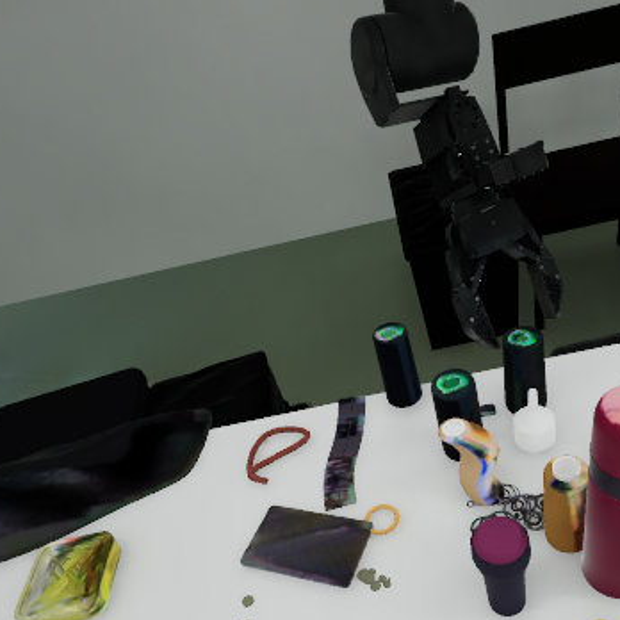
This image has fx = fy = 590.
Input: What is the distance between the camera and the chair seen at column 556, row 198? Use centimetres.
Output: 179.7
Input: The surface at column 551, row 531 and the dark flat rectangle seen at column 300, row 544: which is further from the camera?
Output: dark flat rectangle seen at column 300, row 544
Input: What is the true 3D distance from the dark flat rectangle seen at column 300, row 544 to the yellow small packet seen at column 57, row 588? Use centimetres.
Output: 28.7
Input: How far into the scene is the surface at column 467, row 73, counting from the camera? Use centimetres.
Output: 68.6
Input: How far apart are the chair seen at column 556, row 198 and the surface at column 551, row 531 in real space, point to point? Use centimetres.
Output: 146.6
